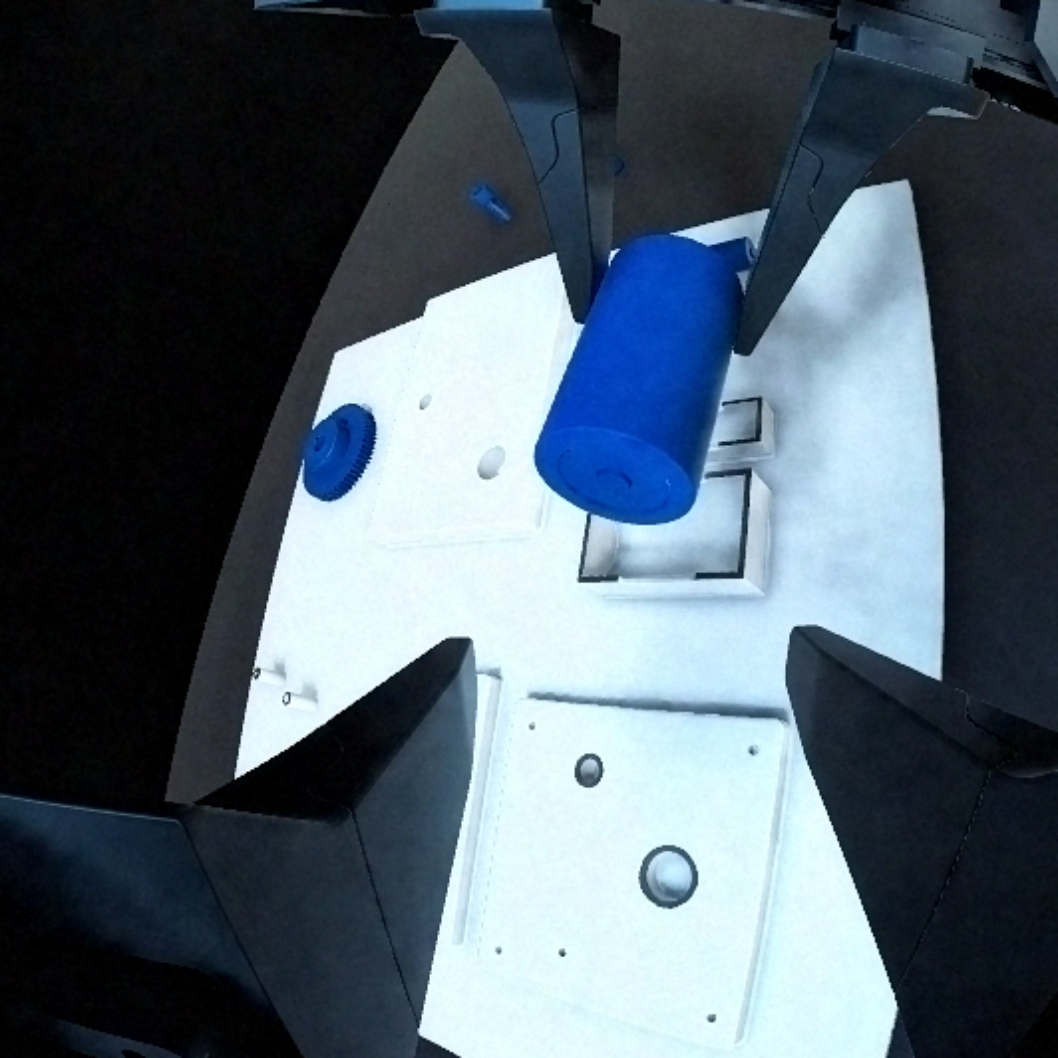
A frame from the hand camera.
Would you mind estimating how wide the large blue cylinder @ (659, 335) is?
~3.1 cm
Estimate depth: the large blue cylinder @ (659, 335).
~13.3 cm
